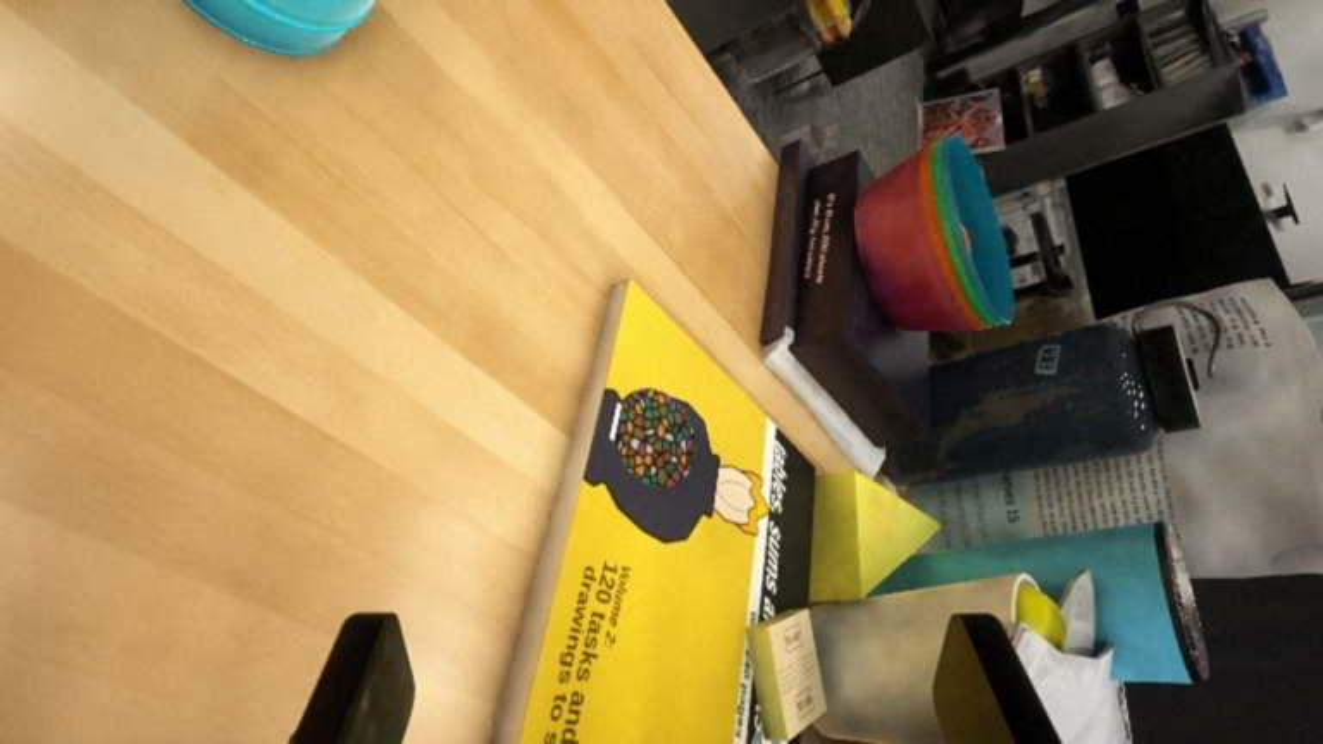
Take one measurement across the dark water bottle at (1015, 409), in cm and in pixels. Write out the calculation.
True span ~ 8.9 cm
Edges: (1005, 346), (1025, 471)
Span in pixels = sqrt((1025 - 1005)**2 + (471 - 346)**2) = 127 px
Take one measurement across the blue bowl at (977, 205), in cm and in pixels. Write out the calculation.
True span ~ 12.5 cm
Edges: (949, 136), (1002, 323)
Span in pixels = sqrt((1002 - 949)**2 + (323 - 136)**2) = 194 px
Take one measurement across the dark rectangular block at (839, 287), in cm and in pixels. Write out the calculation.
True span ~ 18.8 cm
Edges: (806, 187), (892, 444)
Span in pixels = sqrt((892 - 806)**2 + (444 - 187)**2) = 271 px
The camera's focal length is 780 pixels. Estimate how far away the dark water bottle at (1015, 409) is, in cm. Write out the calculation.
Depth = focal length * true span / span in pixels = 780 * 8.9 / 127 = 54.7 cm
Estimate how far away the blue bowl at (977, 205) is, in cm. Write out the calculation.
Depth = focal length * true span / span in pixels = 780 * 12.5 / 194 = 50.3 cm
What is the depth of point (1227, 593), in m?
0.911
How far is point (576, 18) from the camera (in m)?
0.397
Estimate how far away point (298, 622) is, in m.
0.216
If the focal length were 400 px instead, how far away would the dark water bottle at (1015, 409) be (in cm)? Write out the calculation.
Depth = focal length * true span / span in pixels = 400 * 8.9 / 127 = 28.0 cm
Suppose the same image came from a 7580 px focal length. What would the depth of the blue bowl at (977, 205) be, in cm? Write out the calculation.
Depth = focal length * true span / span in pixels = 7580 * 12.5 / 194 = 488.4 cm
